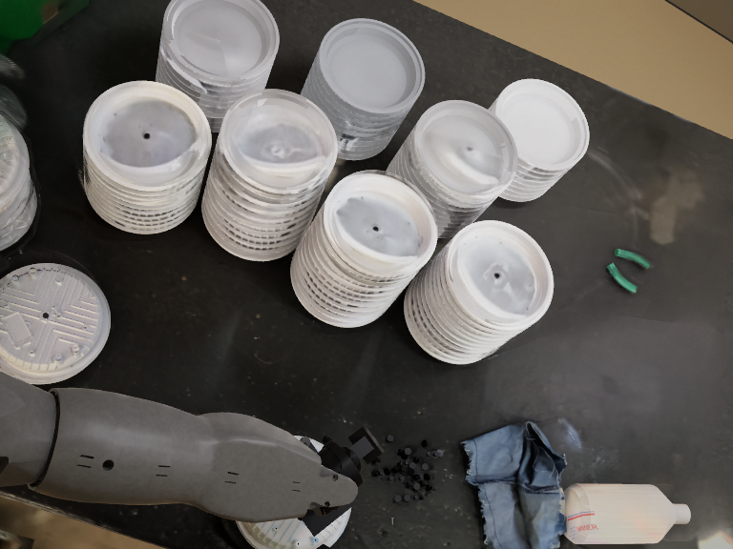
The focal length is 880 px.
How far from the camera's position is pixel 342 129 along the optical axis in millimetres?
1369

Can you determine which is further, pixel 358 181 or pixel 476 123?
pixel 476 123

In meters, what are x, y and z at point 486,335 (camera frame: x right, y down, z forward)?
(0.170, 0.087, 1.253)

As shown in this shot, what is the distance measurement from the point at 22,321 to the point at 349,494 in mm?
520

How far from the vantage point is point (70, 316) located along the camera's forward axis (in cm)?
119.2

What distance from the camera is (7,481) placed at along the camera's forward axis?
31.21 inches

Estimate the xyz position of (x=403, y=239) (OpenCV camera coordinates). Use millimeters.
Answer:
(53, -51, 1280)

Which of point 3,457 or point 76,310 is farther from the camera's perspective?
point 76,310

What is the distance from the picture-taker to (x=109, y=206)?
1.232 meters

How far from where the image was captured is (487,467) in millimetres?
1338

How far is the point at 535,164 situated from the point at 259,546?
0.713 m

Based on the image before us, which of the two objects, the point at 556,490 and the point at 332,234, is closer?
the point at 332,234

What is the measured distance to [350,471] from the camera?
968mm

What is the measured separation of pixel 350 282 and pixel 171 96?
0.360 m

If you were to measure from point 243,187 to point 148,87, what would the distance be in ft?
0.623

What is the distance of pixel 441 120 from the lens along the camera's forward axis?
136.3 centimetres

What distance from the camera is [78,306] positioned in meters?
1.199

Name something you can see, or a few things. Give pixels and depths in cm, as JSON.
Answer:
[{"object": "blue denim rag", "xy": [504, 459], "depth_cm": 134.9}]
